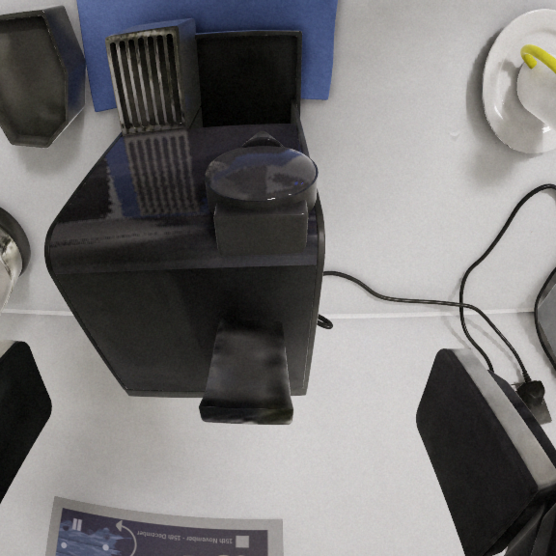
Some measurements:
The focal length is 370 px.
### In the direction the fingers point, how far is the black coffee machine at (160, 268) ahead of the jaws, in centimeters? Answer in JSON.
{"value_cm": 11.7}

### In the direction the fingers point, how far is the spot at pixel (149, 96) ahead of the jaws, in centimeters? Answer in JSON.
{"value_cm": 25.3}

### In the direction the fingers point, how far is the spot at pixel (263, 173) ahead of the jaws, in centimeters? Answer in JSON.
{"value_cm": 12.4}

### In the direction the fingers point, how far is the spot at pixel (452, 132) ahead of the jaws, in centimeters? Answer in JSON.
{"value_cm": 34.8}

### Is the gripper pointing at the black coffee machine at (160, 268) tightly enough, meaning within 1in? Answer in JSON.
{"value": false}

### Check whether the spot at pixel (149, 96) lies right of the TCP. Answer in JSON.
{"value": false}

